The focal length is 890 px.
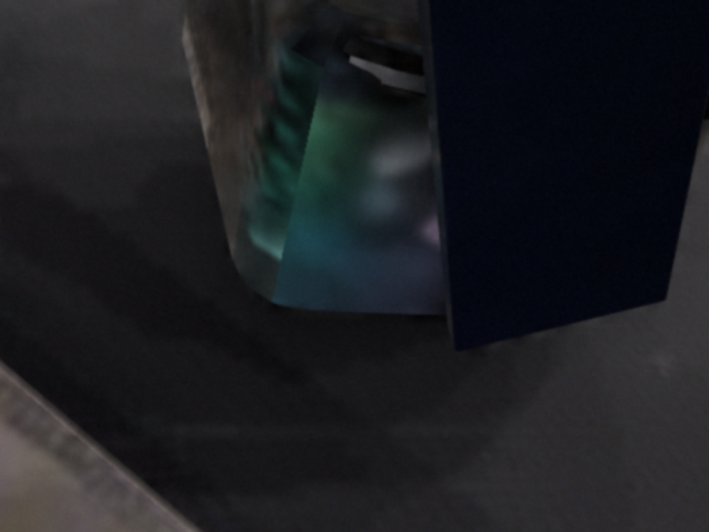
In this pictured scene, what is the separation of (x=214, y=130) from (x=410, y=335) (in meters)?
0.04

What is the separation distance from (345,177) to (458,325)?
2.1 cm

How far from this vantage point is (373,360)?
0.14m

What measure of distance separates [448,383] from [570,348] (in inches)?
0.96

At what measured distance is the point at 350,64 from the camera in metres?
0.09

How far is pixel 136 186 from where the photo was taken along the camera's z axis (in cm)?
15.3

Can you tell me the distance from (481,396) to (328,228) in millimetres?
48

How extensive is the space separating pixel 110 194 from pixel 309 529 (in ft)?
0.22

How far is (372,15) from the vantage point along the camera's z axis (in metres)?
0.09

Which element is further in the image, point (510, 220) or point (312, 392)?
point (312, 392)

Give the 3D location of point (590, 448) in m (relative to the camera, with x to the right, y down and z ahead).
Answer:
(0.035, 0.027, 0.132)

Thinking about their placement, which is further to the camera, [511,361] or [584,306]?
[511,361]

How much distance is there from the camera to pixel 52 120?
16.1cm

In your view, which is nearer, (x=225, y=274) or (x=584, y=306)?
(x=584, y=306)

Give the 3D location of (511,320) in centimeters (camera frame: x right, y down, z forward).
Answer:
(1.8, 0.6, 10.2)

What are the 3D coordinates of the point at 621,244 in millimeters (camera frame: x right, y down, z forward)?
(29, -2, 95)

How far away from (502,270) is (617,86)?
0.99 inches

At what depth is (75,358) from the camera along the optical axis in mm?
126

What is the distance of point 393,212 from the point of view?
10.0cm

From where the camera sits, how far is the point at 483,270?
9.4 cm

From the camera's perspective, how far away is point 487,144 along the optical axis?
81 millimetres
